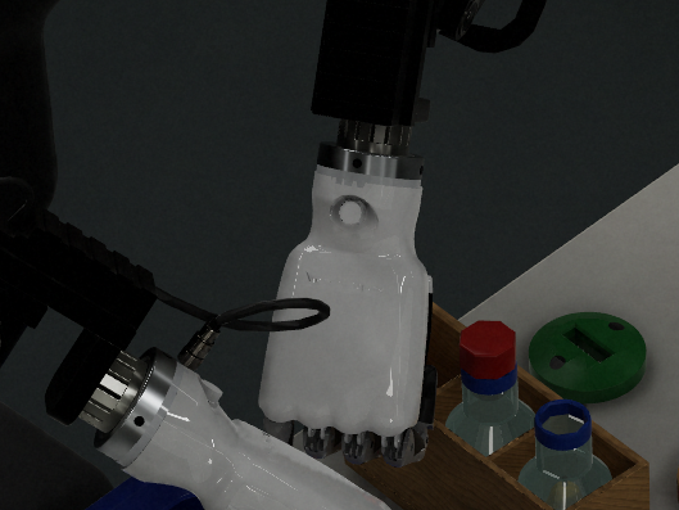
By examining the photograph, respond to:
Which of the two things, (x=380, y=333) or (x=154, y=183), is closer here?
(x=380, y=333)

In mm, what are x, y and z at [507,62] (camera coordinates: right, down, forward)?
(140, -160, 4162)

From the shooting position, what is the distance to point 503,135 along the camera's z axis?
13.420 feet

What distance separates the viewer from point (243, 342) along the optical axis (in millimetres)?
3916

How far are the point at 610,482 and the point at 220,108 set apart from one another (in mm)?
1569

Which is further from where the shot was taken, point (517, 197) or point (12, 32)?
point (517, 197)

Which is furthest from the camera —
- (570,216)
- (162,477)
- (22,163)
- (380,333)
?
(570,216)

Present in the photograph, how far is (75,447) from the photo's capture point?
383.5 cm

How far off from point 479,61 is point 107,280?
6.465 feet

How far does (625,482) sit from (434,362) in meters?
0.174

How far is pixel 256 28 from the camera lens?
13.825ft

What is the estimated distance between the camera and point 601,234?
9.459 ft

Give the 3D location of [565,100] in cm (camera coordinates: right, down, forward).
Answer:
(18.6, -12.7, 412.0)

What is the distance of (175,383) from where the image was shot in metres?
2.235

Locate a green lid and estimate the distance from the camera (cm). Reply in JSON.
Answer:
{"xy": [627, 348], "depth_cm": 278.5}

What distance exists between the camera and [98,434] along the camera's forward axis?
7.406ft

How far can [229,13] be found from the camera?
4232 millimetres

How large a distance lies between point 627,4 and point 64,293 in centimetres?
204.9
